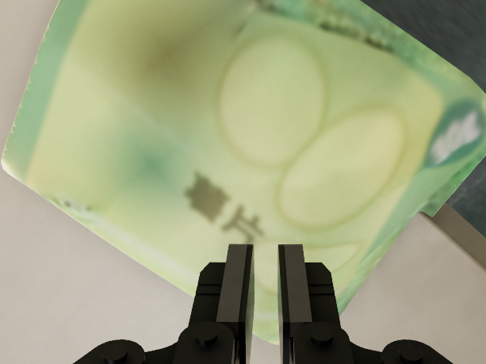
> gripper axis vs the spot at pixel (165, 120): inside 3 cm?
No
> Need to know: does aligning with the spot at pixel (139, 182) require a leftward move of the jaws?
Yes
> Determine the axial distance between the fingertips and the spot at pixel (165, 120). Use cm. Tell me briefly.
Close to 4.6 cm.
